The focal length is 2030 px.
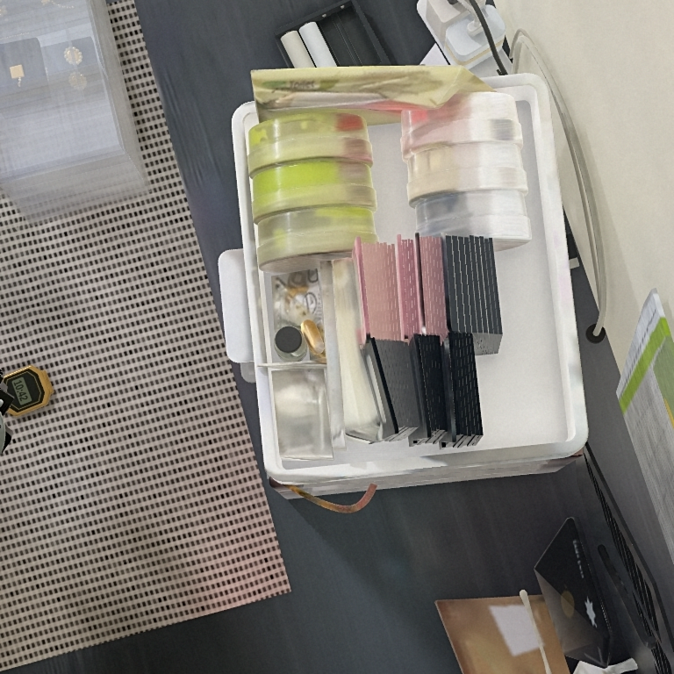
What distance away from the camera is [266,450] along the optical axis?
1.249 metres

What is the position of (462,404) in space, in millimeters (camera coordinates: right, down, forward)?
(73, 39, 1180)

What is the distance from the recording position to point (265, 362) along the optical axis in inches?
49.43

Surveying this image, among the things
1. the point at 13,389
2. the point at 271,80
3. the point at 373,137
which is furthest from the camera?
the point at 13,389

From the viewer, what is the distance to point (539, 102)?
1.271 metres

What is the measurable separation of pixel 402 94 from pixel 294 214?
0.319 feet

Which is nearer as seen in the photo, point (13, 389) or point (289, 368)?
point (289, 368)

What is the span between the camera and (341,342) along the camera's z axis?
4.010 ft

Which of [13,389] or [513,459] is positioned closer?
[513,459]

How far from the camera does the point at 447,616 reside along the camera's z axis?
1401mm

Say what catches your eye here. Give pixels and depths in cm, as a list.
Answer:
- black pouch [566,590]: 133.3 cm
- small clear box [304,386]: 125.0 cm

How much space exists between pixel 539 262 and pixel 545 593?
0.231m

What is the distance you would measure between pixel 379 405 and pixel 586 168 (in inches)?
9.61

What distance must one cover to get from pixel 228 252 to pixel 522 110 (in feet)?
0.692

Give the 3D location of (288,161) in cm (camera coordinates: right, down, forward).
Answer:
(-3.0, -10.6, 123.2)

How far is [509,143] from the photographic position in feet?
4.083

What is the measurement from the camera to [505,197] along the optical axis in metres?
1.236

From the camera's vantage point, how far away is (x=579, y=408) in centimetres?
124.8
